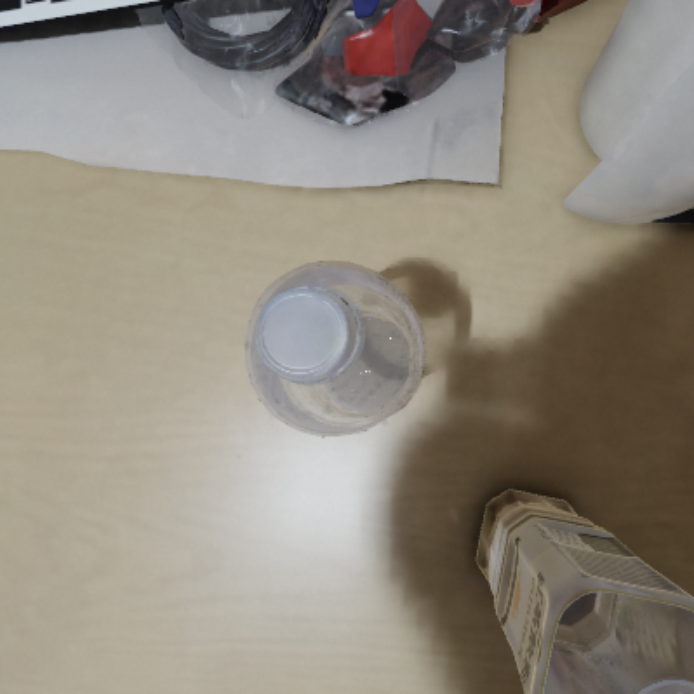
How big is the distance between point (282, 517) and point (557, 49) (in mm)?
367

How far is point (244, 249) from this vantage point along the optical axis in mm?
363

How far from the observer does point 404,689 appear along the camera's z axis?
32.4cm

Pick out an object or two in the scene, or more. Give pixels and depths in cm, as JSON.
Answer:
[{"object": "clear bottle", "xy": [557, 609], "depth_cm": 16.5}]

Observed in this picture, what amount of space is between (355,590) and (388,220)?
245mm

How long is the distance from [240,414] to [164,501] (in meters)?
0.08

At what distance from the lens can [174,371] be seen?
0.36 meters

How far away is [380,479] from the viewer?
0.34m

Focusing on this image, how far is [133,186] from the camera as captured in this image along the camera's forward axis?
377 mm

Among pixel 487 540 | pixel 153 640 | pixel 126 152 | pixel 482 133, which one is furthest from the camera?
pixel 126 152

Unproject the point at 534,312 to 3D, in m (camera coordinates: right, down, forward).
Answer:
(0.126, -0.023, 0.332)

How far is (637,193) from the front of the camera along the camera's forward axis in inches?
10.79

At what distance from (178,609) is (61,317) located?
0.21 meters

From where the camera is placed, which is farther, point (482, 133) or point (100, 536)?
point (100, 536)

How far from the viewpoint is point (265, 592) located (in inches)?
13.46

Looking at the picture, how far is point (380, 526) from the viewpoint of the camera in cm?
33.5

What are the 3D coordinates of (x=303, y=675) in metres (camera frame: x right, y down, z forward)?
(-0.026, 0.212, 0.334)
